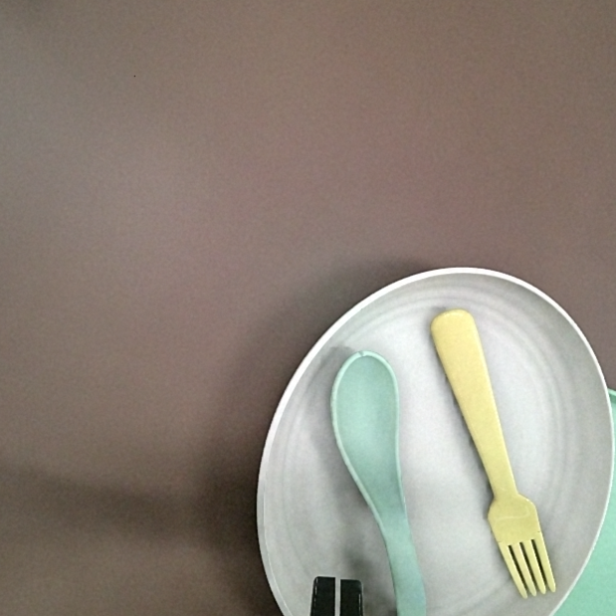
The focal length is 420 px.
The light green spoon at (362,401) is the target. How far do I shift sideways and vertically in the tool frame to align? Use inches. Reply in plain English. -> The alignment correction needed for the light green spoon at (362,401) in the gripper's frame is 0.5 in to the right and 2.0 in up.
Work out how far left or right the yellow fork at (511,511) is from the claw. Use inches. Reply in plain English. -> Seen from the wrist camera, the yellow fork at (511,511) is offset from the fingertips by 3.7 in to the right.
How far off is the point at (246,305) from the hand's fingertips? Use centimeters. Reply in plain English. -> Straight-line range from the fingertips to the point at (246,305): 12.0 cm.
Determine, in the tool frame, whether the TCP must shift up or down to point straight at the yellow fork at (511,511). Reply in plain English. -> For pointing at the yellow fork at (511,511), the required vertical shift in the end effector's frame is down.
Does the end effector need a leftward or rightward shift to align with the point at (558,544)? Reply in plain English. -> Aligning the TCP with the point at (558,544) requires a shift to the right.
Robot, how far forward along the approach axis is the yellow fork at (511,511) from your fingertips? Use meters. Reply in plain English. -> The forward offset of the yellow fork at (511,511) from the gripper's fingertips along the approach axis is 0.088 m.
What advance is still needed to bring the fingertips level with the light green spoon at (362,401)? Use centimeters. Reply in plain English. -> The fingertips would come level with the light green spoon at (362,401) after a forward move of 6.5 cm.
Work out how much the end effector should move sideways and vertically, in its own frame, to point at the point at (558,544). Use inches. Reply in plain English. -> The in-plane displacement from the gripper axis to the point at (558,544) amounts to 4.9 in to the right and 1.5 in down.
